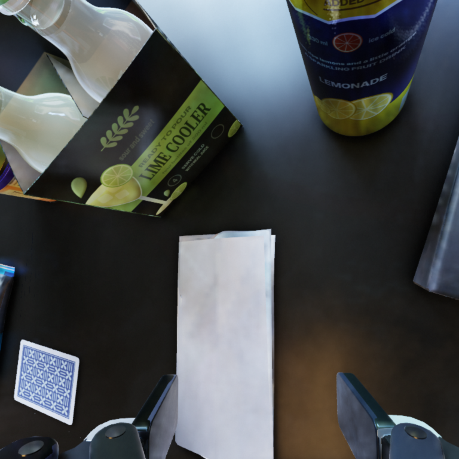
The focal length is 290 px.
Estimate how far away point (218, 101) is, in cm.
18.9
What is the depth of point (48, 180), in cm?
15.2
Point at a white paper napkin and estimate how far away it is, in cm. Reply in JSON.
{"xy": [236, 265], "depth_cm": 21.1}
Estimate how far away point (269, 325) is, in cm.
20.3
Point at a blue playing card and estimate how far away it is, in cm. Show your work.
Position in the image: (55, 377)
Edges: (42, 412), (50, 348)
Span in pixels = √((50 − 42)² + (412 − 348)²) = 64 px
True span ≈ 6.4 cm
Distance from the camera = focal length × true span ÷ span in pixels = 290 × 6.4 ÷ 64 = 29.0 cm
